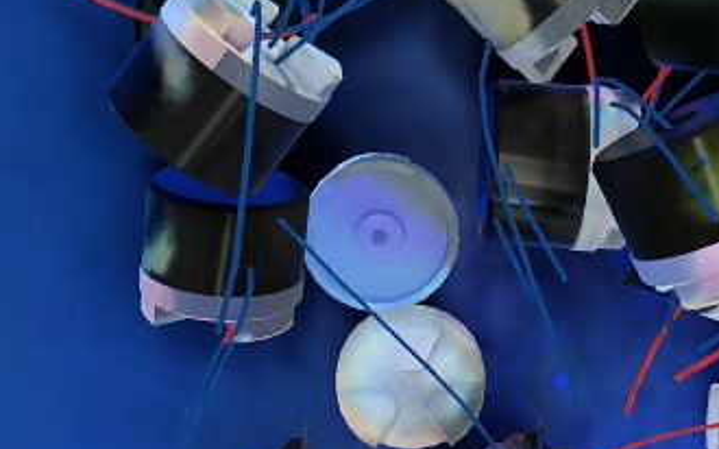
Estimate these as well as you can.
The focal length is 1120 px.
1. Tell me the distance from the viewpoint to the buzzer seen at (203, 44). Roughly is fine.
11 cm
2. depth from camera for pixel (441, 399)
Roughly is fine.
15 cm
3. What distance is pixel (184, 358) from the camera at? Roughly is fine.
15 cm
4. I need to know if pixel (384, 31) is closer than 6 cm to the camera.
no
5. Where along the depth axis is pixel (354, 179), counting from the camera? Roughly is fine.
14 cm
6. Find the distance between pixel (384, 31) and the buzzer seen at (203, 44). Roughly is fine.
3 cm
